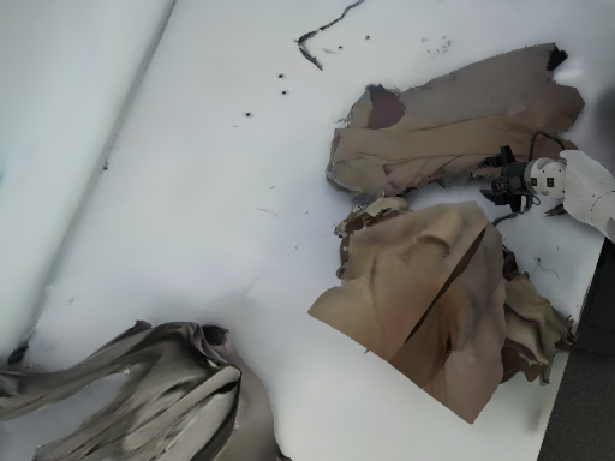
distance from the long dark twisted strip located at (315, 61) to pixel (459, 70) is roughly 0.36m
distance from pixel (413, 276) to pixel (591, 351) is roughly 1.28m
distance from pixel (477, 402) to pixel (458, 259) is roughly 0.29m
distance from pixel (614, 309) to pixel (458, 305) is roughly 1.28m
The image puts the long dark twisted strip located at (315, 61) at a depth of 2.51m.
